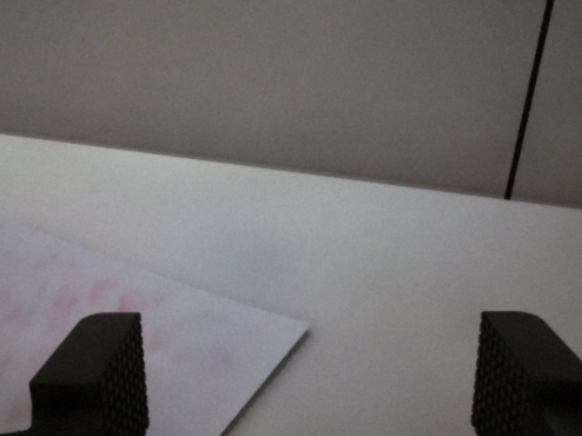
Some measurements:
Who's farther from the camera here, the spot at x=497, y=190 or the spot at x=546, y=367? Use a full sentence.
Of the pair the spot at x=497, y=190 and the spot at x=546, y=367, the one farther out is the spot at x=497, y=190.
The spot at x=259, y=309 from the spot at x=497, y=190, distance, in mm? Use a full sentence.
distance from the spot at x=259, y=309 to the spot at x=497, y=190 is roughly 234 mm
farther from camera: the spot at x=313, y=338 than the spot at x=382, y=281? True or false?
False
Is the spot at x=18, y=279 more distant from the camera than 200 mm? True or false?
True
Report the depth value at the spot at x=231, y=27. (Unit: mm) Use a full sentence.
Looking through the camera, the spot at x=231, y=27 is about 435 mm away.
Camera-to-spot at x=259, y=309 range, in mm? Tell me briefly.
The spot at x=259, y=309 sits 291 mm from the camera.
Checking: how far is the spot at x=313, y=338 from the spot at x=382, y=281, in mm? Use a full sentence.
The distance from the spot at x=313, y=338 to the spot at x=382, y=281 is 66 mm.
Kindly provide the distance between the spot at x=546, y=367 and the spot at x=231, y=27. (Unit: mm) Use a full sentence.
A string stretched from the spot at x=546, y=367 to the spot at x=231, y=27 would measure 409 mm.
